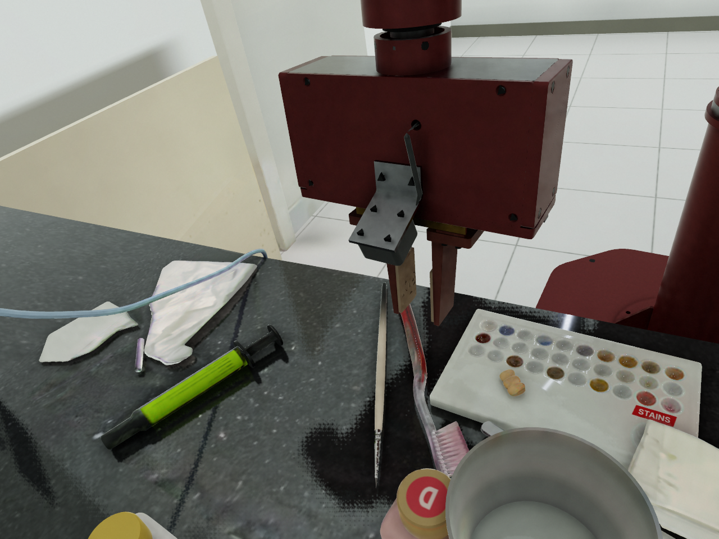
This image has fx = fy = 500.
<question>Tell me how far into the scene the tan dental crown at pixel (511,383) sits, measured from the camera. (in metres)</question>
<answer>The tan dental crown at pixel (511,383) sits about 0.327 meters away.</answer>
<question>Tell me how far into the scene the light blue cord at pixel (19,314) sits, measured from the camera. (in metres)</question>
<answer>The light blue cord at pixel (19,314) sits about 0.284 meters away.</answer>
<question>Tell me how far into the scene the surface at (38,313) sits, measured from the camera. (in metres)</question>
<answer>The surface at (38,313) sits about 0.292 meters away.</answer>
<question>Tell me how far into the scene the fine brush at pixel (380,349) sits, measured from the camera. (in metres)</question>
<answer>The fine brush at pixel (380,349) sits about 0.379 meters away.</answer>
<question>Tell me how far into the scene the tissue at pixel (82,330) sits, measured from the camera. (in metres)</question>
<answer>The tissue at pixel (82,330) sits about 0.452 meters away.</answer>
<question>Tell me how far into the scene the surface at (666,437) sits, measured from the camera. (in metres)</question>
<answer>The surface at (666,437) sits about 0.282 meters away.</answer>
